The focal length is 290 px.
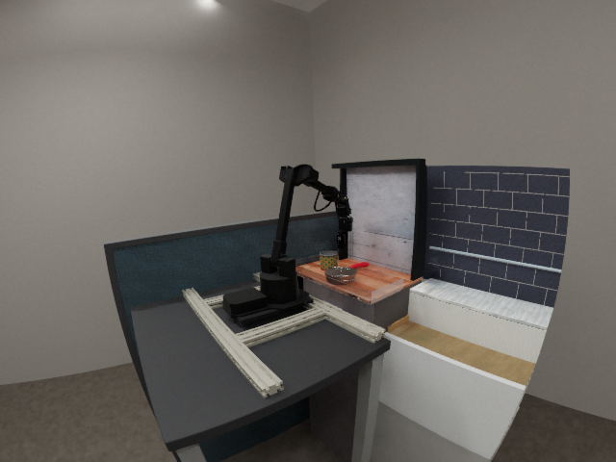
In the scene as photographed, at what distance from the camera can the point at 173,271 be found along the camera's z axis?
2.740 feet

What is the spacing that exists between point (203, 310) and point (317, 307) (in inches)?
11.91

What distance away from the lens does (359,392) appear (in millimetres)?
612

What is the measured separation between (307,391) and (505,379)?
1.640ft

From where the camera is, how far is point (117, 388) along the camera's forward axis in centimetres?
141.2

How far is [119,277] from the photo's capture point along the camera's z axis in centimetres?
72.7

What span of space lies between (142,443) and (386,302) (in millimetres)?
1412

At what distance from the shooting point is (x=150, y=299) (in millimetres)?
793

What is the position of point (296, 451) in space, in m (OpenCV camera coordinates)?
(-0.053, 1.052, 1.089)

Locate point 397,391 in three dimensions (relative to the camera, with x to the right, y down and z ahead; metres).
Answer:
(0.289, 0.520, 0.804)

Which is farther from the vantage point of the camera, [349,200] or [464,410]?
[349,200]

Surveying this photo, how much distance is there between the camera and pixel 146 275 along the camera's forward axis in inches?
30.74

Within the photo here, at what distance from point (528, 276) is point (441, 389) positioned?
0.420 m

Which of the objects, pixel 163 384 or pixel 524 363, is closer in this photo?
pixel 163 384

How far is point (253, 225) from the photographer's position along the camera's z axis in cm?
99.2

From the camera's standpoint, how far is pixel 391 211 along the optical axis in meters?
1.002

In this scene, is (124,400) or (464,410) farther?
(124,400)
